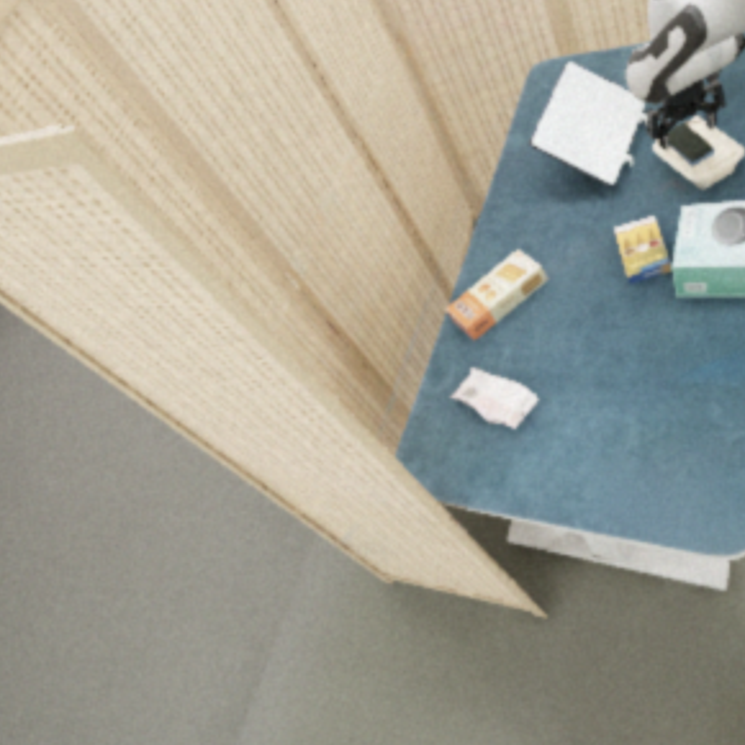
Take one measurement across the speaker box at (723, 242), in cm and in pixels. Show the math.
Physical size ≈ 18.4 cm
Opposite edges: (723, 202), (723, 294)
Apparent size = 294 − 202 = 92 px
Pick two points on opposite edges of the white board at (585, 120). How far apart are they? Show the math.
Physical size ≈ 22.5 cm
Opposite edges: (547, 102), (630, 143)
Apparent size = √((630 − 547)² + (143 − 102)²) = 93 px
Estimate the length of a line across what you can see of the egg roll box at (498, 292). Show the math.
Physical size ≈ 22.7 cm
Opposite edges: (458, 325), (536, 262)
Apparent size = √((536 − 458)² + (325 − 262)²) = 100 px
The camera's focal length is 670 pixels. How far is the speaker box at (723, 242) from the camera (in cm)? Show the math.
Distance from the camera = focal length × physical size / apparent size = 670 × 18.4 / 92 = 134.0 cm
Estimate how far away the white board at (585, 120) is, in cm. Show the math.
Distance from the camera = focal length × physical size / apparent size = 670 × 22.5 / 93 = 162.1 cm
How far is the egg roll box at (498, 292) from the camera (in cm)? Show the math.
Distance from the camera = focal length × physical size / apparent size = 670 × 22.7 / 100 = 152.1 cm
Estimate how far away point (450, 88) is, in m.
2.358
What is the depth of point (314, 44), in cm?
175.1
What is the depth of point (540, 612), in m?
1.794
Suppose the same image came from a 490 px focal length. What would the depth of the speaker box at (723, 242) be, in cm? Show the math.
Distance from the camera = focal length × physical size / apparent size = 490 × 18.4 / 92 = 98.0 cm
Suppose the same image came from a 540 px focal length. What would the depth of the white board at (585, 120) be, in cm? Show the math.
Distance from the camera = focal length × physical size / apparent size = 540 × 22.5 / 93 = 130.6 cm
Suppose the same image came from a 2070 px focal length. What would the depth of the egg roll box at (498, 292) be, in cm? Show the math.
Distance from the camera = focal length × physical size / apparent size = 2070 × 22.7 / 100 = 469.9 cm
